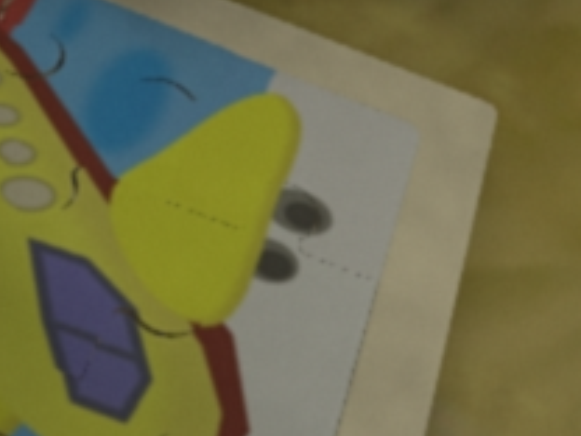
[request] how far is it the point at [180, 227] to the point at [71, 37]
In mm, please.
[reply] 34
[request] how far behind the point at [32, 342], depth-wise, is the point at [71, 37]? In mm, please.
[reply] 31
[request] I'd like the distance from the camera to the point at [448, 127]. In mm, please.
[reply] 198
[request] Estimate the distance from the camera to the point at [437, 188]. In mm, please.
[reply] 190
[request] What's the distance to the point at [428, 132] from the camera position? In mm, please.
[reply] 197
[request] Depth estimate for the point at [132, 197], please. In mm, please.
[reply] 175
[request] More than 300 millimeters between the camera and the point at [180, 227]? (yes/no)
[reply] no
